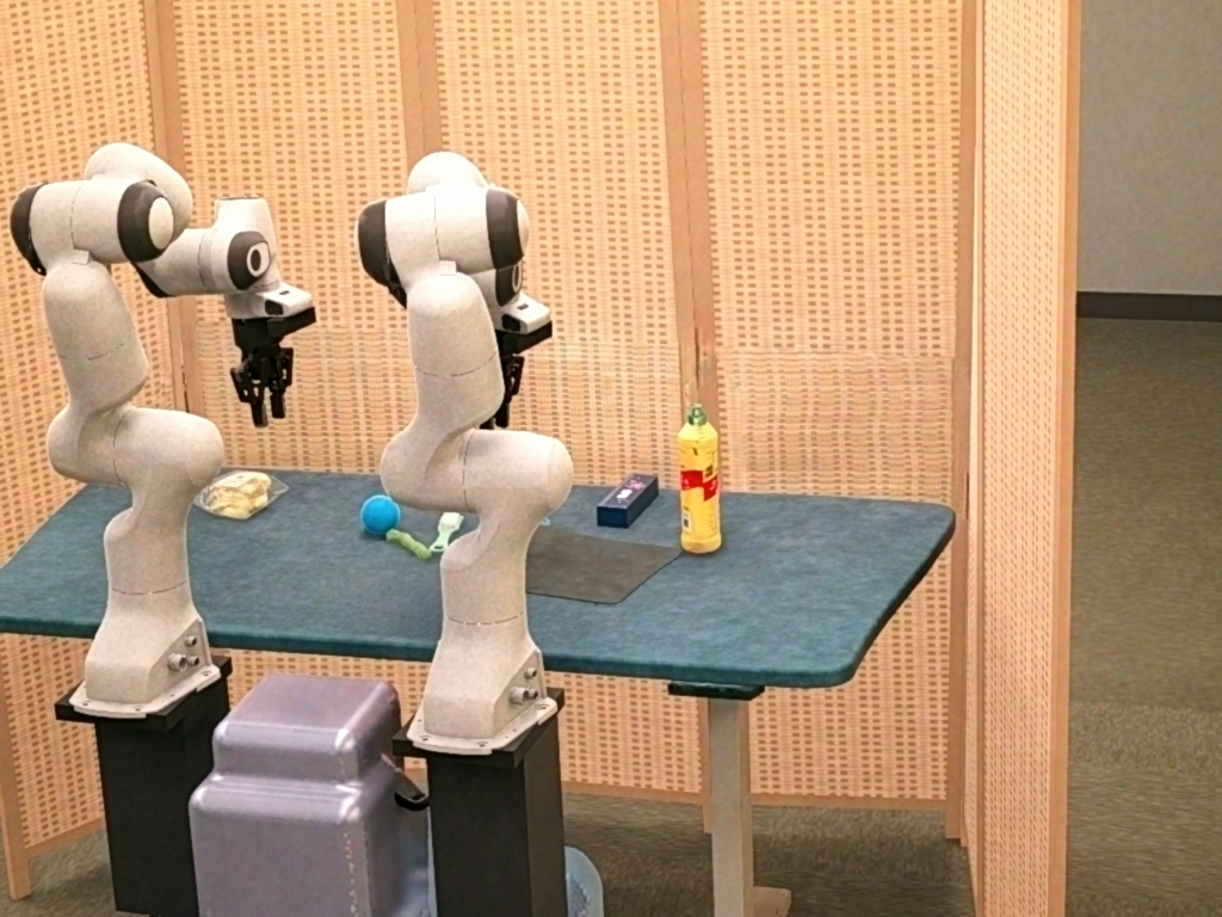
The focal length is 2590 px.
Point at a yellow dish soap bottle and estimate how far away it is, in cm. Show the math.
Location: (695, 438)
Endpoints: (697, 426), (701, 552)
Size in the image = √((701 - 697)² + (552 - 426)²) = 126 px
Physical size ≈ 20.4 cm
Distance from the camera = focal length × physical size / size in the image = 2590 × 20.4 / 126 = 419.3 cm
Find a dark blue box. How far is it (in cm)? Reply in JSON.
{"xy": [628, 499], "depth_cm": 418.3}
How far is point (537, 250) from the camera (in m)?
4.494
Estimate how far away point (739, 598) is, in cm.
385.9
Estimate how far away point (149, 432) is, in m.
3.476
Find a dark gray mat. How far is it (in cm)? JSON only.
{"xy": [581, 571], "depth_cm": 398.4}
